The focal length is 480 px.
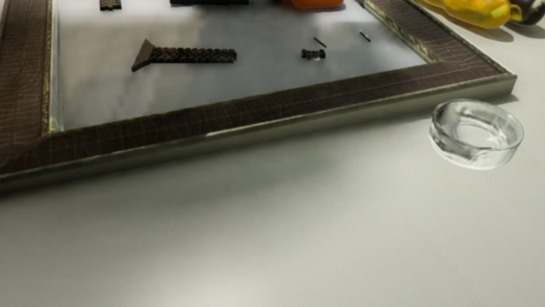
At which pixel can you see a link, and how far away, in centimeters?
(307, 54), 26.7 centimeters

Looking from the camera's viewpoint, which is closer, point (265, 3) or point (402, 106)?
point (402, 106)

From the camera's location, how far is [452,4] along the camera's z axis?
31.5 centimetres

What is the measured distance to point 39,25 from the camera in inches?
11.21

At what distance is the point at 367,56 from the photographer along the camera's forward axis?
270mm

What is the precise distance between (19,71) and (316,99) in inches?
5.99

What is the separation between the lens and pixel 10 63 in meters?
0.251

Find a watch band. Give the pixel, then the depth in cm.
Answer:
[186,56], 26.3 cm

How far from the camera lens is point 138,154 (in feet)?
0.644

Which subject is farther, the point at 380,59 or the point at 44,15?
the point at 44,15

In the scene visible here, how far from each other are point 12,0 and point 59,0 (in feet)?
0.093

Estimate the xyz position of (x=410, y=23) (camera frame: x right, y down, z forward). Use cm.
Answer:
(8.4, -7.9, 29.1)

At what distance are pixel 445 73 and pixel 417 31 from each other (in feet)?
0.154

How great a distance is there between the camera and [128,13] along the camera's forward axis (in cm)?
31.1

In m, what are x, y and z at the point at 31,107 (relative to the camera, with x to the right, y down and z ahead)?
(-0.111, -0.021, 0.221)

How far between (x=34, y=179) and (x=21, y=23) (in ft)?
0.475

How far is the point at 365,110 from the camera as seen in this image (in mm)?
224

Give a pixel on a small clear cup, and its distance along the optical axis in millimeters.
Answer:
[494,143], 216 millimeters

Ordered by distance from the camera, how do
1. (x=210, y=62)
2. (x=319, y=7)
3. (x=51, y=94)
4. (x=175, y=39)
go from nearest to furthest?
(x=51, y=94) → (x=210, y=62) → (x=175, y=39) → (x=319, y=7)

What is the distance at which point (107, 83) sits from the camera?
0.246 metres
